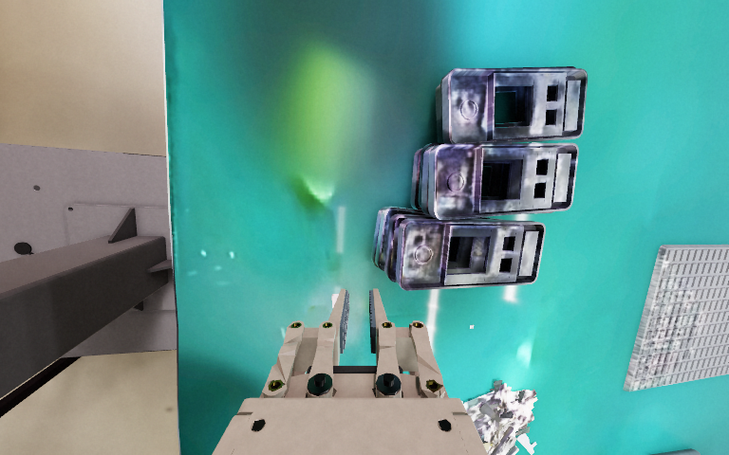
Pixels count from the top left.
depth separation pixel x=327, y=71 to pixel x=153, y=370:
73.2 cm
camera range gap pixel x=611, y=136 over pixel x=315, y=343:
12.8 cm
pixel x=315, y=343 → pixel x=611, y=136 length:
36.7 cm
distant one of pixel x=618, y=179, the stack housing at x=460, y=171:
pixel x=618, y=179
pixel x=53, y=58 depth from viewpoint:
71.7 cm
